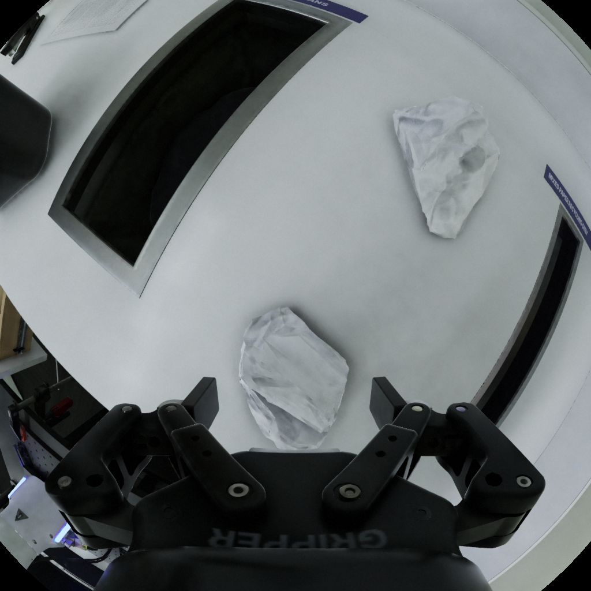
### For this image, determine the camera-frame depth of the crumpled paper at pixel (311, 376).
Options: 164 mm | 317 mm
164 mm

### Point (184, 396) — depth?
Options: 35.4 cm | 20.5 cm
20.5 cm

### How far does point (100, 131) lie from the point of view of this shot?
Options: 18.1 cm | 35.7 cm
18.1 cm

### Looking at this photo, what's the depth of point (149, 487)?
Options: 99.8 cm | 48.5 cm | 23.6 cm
99.8 cm

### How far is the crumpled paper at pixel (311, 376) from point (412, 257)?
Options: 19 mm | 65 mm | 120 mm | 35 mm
120 mm

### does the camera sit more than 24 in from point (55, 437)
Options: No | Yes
No

